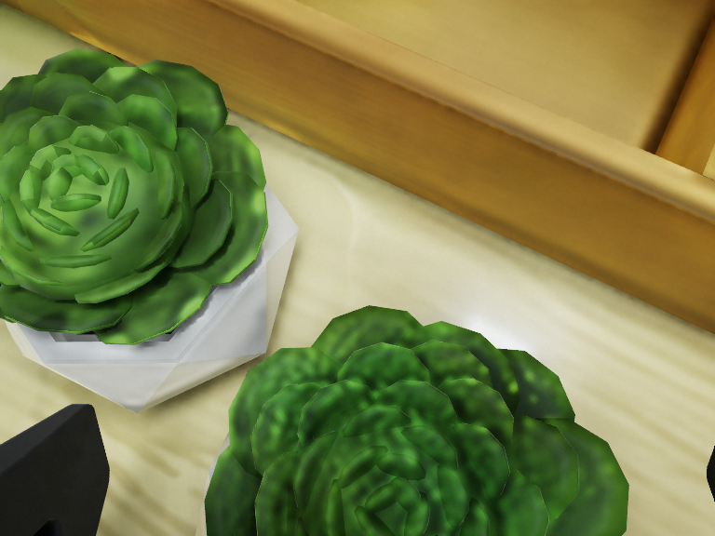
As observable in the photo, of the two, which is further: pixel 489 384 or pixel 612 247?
pixel 612 247

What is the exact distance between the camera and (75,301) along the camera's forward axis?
0.123 metres

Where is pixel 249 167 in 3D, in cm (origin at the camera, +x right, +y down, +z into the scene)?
(-2.2, -2.0, 13.0)

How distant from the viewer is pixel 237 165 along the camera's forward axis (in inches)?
5.17

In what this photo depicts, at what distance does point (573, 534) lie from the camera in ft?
0.358

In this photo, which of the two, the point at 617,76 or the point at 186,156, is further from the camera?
the point at 617,76

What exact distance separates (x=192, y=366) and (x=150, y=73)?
6.1 cm

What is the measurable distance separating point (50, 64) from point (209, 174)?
0.047 metres

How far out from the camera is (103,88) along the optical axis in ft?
0.428

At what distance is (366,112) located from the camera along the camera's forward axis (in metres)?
0.144

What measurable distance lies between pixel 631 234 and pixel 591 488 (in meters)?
0.055

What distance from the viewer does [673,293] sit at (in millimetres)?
150

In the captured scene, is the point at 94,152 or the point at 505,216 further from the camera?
the point at 505,216

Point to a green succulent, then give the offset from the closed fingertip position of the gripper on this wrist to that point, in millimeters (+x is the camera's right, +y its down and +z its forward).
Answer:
(153, 291), offset (-47, -19, 33)

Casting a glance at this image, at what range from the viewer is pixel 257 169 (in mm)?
130

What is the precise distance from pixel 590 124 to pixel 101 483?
0.482 feet

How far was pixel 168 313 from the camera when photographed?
0.399 ft

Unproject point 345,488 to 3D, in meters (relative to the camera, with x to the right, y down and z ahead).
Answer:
(-0.002, 0.034, 0.101)
